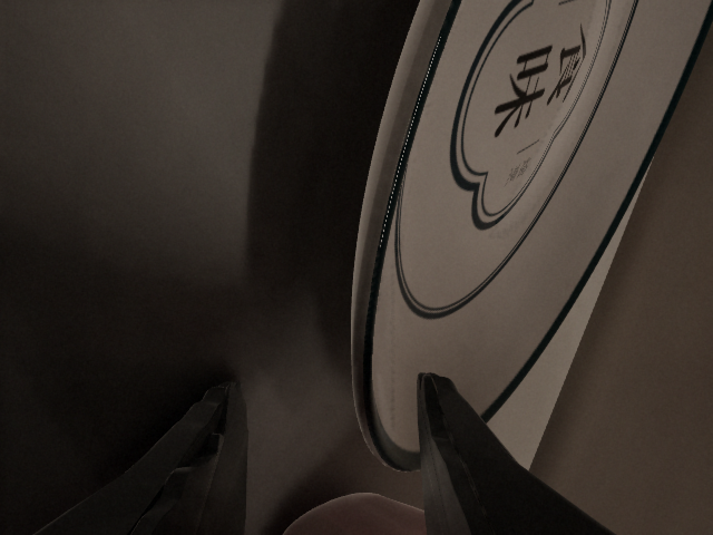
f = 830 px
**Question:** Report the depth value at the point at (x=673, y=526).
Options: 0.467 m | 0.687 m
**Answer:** 0.467 m

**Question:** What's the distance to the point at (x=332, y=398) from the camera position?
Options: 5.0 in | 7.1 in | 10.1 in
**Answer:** 7.1 in

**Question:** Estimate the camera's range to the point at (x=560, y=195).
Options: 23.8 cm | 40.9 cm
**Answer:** 23.8 cm

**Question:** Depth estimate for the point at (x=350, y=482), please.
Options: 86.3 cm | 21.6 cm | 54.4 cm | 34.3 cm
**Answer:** 21.6 cm

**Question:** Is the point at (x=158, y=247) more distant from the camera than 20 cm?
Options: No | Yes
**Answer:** No

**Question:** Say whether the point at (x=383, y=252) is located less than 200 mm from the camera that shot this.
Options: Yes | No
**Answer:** Yes

